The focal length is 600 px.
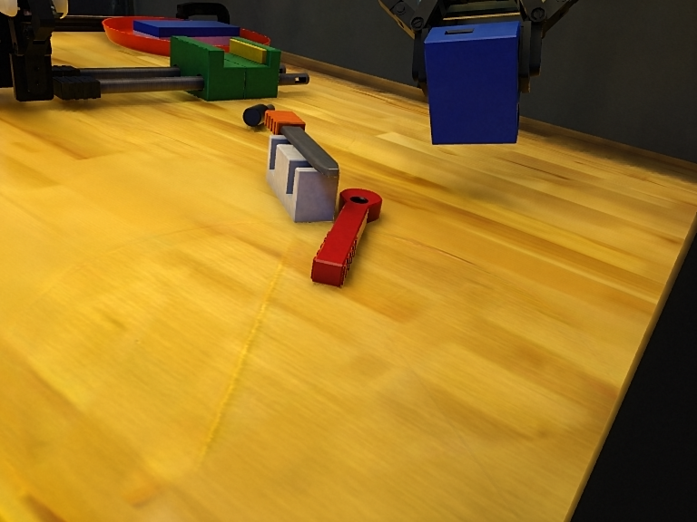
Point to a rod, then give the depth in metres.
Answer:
(63,84), 0.541 metres

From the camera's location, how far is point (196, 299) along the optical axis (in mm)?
296

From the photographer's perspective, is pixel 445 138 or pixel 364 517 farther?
pixel 445 138

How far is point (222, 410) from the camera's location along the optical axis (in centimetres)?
22.9

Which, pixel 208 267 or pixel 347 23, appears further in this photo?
pixel 347 23

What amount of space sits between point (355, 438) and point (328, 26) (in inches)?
41.12

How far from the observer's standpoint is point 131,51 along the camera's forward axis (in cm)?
84.6

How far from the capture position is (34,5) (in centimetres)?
47.7

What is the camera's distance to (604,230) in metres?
0.464

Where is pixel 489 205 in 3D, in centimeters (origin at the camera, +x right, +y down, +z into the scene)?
(11.2, -4.4, 47.9)

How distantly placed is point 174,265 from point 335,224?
98 millimetres

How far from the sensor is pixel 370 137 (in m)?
0.613

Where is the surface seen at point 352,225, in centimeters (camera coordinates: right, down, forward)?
(0.2, -2.2, 36.8)

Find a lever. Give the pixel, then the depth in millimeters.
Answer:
[330, 256], 325 millimeters

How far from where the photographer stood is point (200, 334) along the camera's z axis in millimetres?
270

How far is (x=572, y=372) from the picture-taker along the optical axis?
0.933ft

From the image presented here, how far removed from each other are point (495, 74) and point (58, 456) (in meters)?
0.347

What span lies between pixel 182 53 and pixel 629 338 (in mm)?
543

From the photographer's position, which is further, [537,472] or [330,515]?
[537,472]
